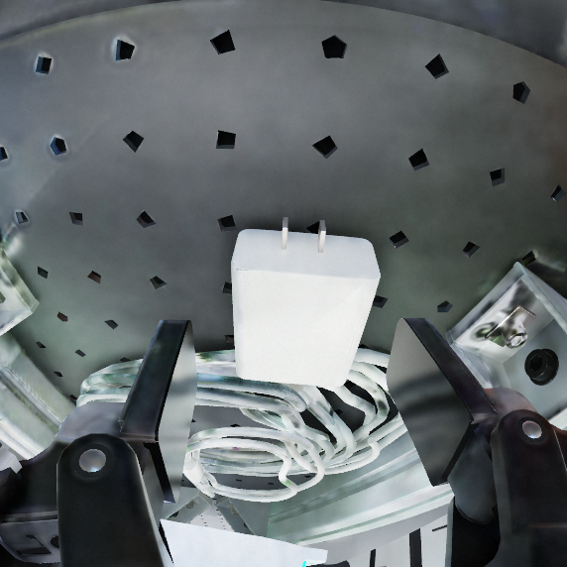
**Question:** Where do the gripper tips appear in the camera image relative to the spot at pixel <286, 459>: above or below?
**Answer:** Above.

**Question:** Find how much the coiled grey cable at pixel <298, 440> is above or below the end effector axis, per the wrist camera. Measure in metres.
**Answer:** Down: 0.059 m.

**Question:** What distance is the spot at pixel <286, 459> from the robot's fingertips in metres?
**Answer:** 0.073 m.

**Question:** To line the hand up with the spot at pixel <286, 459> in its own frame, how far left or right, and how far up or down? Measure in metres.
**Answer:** Right: 0.004 m and down: 0.070 m.

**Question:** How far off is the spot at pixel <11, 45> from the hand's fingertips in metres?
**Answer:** 0.116 m.

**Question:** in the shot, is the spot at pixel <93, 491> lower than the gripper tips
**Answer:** Yes.

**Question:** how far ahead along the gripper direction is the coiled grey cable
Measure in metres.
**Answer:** 0.018 m.

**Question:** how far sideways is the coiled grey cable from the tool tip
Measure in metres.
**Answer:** Right: 0.008 m.

